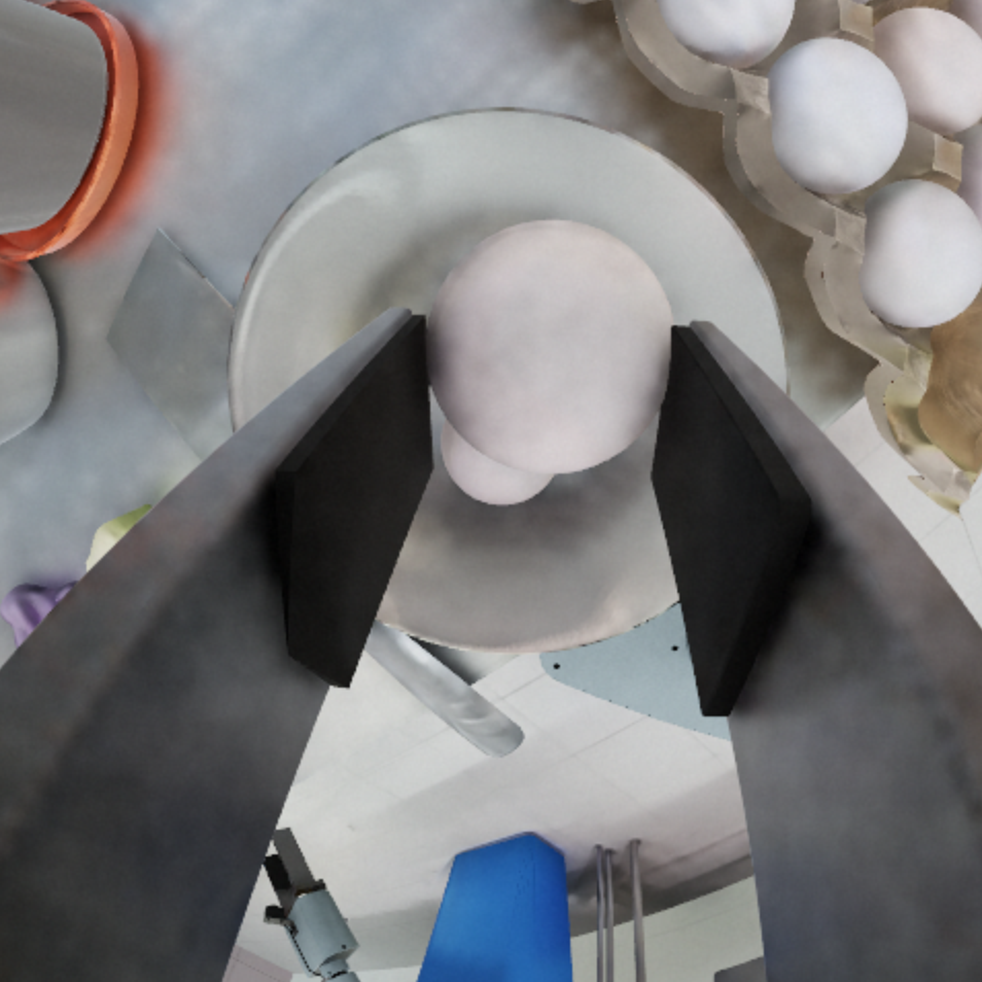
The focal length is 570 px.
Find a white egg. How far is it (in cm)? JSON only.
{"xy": [589, 359], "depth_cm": 7.4}
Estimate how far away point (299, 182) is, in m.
0.209
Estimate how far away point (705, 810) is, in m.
1.540
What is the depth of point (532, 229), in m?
0.082
